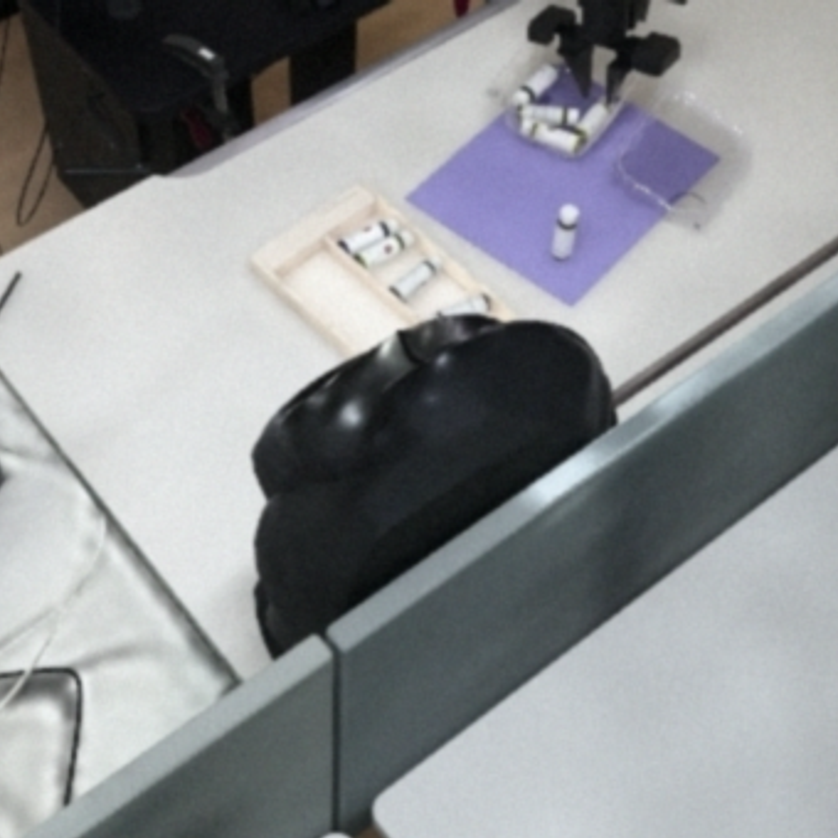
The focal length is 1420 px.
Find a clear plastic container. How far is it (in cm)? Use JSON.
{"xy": [669, 173], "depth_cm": 178.8}
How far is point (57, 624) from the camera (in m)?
1.463
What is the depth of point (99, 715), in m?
1.416
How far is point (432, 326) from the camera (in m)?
1.153
